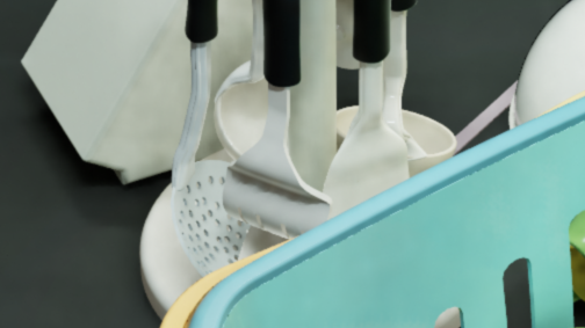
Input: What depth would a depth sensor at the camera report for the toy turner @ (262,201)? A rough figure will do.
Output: approx. 1.2 metres
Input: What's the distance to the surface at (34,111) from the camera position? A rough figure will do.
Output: approx. 1.3 metres
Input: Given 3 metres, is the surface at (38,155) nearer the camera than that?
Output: yes
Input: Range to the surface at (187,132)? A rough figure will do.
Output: approx. 1.2 metres
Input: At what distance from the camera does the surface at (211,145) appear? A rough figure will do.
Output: approx. 1.3 metres
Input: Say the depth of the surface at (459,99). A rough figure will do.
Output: approx. 1.3 metres
